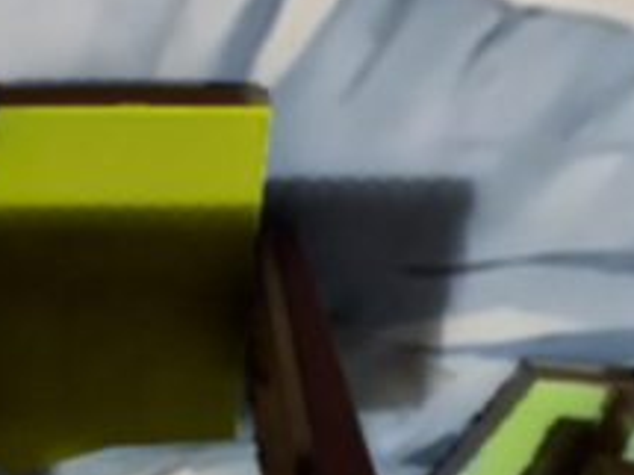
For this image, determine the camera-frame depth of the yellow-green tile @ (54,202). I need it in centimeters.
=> Approximately 13.9 cm.
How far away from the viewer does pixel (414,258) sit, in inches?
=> Maybe 6.4 in.
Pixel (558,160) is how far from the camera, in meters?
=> I'd say 0.156 m.
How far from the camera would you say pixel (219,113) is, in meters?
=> Pixel (219,113) sits about 0.134 m away.
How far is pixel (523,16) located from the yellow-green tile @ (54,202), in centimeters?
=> Around 6.2 cm.
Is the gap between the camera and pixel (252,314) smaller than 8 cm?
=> No
